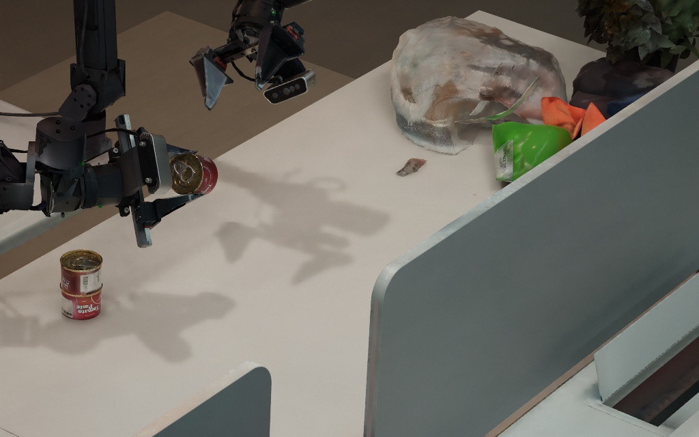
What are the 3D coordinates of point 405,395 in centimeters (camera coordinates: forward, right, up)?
(292.2, 6.3, -19.8)

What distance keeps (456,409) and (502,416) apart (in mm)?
123

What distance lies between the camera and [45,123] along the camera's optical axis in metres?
3.21

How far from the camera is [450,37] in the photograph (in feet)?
12.64

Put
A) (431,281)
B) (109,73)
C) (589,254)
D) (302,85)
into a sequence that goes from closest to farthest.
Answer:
(431,281), (589,254), (302,85), (109,73)

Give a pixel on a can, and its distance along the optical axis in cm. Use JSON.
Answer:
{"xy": [84, 271], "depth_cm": 330.5}

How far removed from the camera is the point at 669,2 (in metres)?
3.85

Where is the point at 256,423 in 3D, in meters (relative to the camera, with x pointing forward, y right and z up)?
(2.667, -0.095, -0.209)

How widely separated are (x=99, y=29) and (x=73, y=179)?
45.6 centimetres

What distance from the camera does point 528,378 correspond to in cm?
317.1

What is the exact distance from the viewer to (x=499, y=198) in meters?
2.97

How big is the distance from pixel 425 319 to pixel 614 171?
405 millimetres

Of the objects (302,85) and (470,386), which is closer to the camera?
(470,386)

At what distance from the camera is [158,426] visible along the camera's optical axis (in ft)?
8.29

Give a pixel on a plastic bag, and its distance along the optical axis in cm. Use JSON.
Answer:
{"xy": [481, 88], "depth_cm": 378.4}

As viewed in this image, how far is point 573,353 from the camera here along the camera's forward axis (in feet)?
10.68

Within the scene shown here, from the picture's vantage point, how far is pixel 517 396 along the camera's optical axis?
316.0cm

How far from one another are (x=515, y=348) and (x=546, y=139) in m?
0.65
